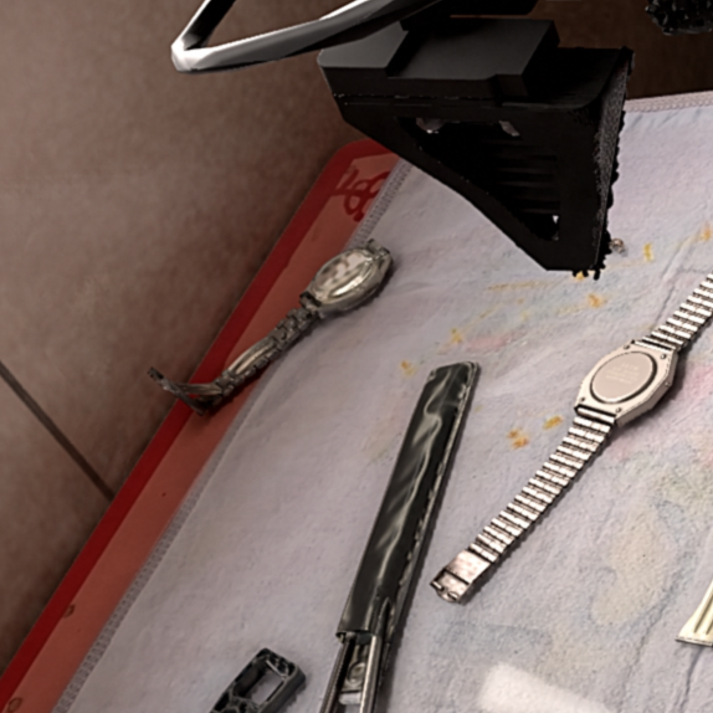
Quick one: depth of the black tool pouch at (446,393)?
The camera's distance to the black tool pouch at (446,393) comes out to 69.0 cm.
Tell me: the surface at (323,20) or the surface at (444,121), which is nearer the camera?
For the surface at (323,20) versus the surface at (444,121), closer to the camera is the surface at (323,20).
i need the depth for the surface at (625,60)
From the lens, the surface at (625,60) is about 38.2 cm away.
How far is the surface at (395,149) from the surface at (323,20)?
The actual distance between the surface at (395,149) and the surface at (323,20) is close to 7.8 cm.
At what distance from the camera does the surface at (395,149) appear?
The range from the camera to the surface at (395,149) is 41.7 cm.
Camera distance of the surface at (405,506)?
In this image, the depth of the surface at (405,506) is roughly 64.8 cm.
Say the depth of the surface at (468,545).
From where the picture was taken, the surface at (468,545) is about 62.7 cm away.
i need the depth for the surface at (419,153)
The estimated depth of the surface at (419,153) from the camera is 41.6 cm.
